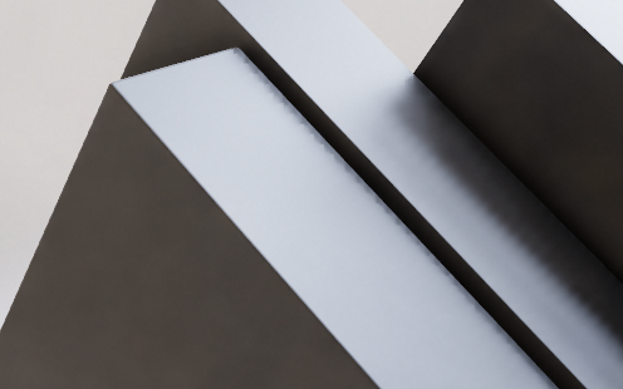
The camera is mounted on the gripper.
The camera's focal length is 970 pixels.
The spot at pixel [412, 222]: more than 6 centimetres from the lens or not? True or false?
True.
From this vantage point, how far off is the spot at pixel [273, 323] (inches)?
~3.5 inches.
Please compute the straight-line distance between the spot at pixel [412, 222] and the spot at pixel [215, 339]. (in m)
~0.022 metres.
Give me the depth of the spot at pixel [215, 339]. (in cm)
~9.4 centimetres.
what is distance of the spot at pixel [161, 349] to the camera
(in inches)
~3.9 inches.
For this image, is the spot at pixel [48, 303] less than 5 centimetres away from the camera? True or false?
False.
